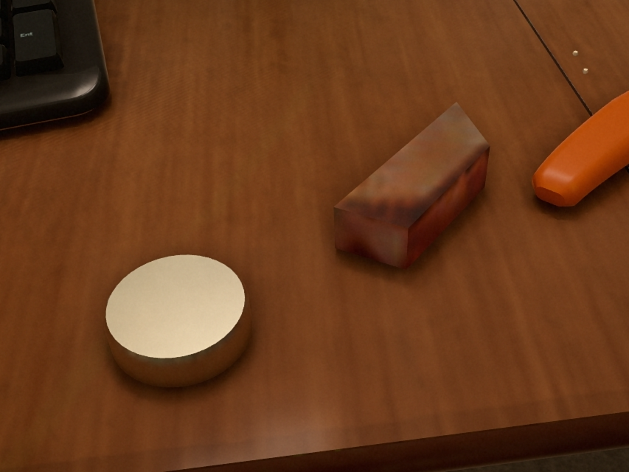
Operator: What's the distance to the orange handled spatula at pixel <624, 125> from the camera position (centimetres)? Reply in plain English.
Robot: Seen from the camera, the orange handled spatula at pixel <624, 125> lies at a depth of 25.9 centimeters.
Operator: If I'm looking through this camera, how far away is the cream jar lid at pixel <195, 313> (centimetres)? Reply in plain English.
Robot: Seen from the camera, the cream jar lid at pixel <195, 313> lies at a depth of 21.1 centimeters.
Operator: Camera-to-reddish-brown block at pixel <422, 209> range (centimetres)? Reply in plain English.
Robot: The reddish-brown block at pixel <422, 209> has a depth from the camera of 22.9 centimeters.
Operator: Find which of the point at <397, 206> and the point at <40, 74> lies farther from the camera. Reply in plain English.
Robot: Of the point at <397, 206> and the point at <40, 74>, the more distant from the viewpoint is the point at <40, 74>.
